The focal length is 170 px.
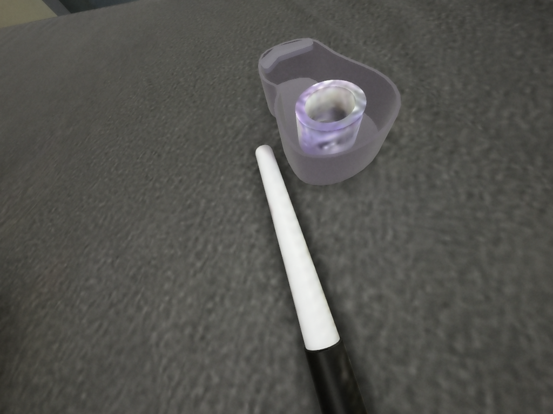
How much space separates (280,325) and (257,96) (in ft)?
0.43

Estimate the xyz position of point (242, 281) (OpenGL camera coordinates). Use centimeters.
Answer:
(-1.5, -3.2, -7.3)

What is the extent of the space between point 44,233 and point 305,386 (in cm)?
17.5

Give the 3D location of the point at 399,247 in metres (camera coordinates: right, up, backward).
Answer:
(0.048, -0.016, -0.066)

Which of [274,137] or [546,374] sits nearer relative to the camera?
[546,374]

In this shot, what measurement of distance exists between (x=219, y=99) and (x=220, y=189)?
76 millimetres

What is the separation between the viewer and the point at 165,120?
0.13 metres

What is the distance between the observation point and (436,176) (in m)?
0.07

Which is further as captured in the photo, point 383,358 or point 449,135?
point 449,135

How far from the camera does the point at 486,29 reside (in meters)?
0.10

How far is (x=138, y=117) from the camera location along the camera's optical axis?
0.14m

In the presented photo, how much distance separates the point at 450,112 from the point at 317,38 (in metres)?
0.11

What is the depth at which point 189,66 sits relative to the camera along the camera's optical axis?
0.15m

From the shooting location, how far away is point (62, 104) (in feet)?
0.58

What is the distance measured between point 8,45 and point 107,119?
1.491 feet

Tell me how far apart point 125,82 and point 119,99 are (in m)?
0.03

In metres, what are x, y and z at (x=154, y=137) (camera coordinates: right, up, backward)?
(-0.089, 0.051, -0.124)

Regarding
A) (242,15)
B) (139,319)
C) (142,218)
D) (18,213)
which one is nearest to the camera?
(139,319)

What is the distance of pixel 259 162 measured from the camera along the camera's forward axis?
0.08 meters

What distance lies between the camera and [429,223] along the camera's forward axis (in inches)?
2.63

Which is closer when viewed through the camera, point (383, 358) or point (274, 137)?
point (383, 358)

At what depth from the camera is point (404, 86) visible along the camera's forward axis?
3.60 inches

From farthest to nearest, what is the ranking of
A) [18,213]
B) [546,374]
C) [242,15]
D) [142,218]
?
[242,15] > [18,213] > [142,218] > [546,374]
